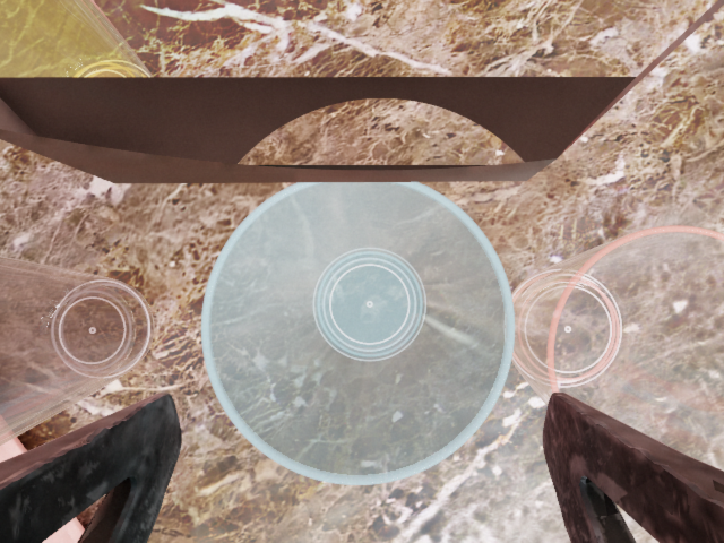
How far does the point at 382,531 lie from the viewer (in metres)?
0.215

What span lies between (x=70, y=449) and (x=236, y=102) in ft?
0.247

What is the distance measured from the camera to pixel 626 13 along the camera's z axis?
0.708 ft

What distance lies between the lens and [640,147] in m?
0.213

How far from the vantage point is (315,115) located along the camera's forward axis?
0.222 meters

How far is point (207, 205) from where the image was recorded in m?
0.224

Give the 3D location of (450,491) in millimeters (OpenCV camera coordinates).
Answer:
(47, 116, 213)

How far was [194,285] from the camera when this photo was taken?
0.223m

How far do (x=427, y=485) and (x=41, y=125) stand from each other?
235mm

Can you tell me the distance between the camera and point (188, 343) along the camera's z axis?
222 millimetres

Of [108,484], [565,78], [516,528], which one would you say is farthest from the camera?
[516,528]

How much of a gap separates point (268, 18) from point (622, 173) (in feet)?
0.686

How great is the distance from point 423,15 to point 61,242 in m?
0.231

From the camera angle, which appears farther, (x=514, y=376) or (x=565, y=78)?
(x=514, y=376)

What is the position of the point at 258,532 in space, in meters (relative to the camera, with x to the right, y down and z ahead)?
(-0.054, 0.137, 0.218)

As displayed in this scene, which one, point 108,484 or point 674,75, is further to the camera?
point 674,75

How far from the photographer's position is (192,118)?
1.7 centimetres
